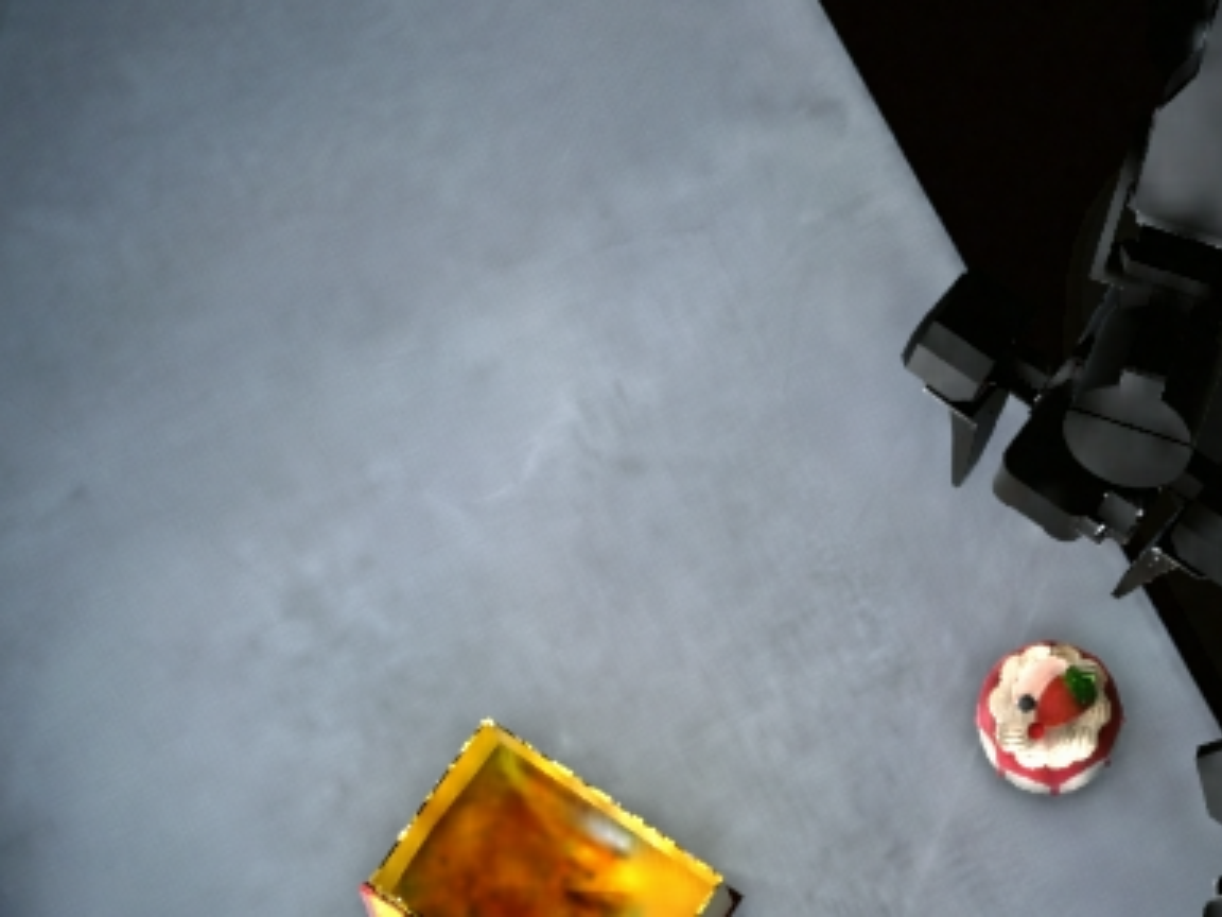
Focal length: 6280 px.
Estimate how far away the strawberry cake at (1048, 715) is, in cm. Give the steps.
Real size: about 7.4 cm
Opposite edges: (1023, 646), (1075, 786)
Size in the image = sqrt((1075 - 1023)^2 + (786 - 646)^2) = 149 px
Distance from the camera = focal length * real size / size in the image = 6280 * 7.4 / 149 = 311.9 cm
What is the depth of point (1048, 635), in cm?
297.9
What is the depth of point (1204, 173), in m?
2.701
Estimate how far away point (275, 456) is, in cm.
301.0
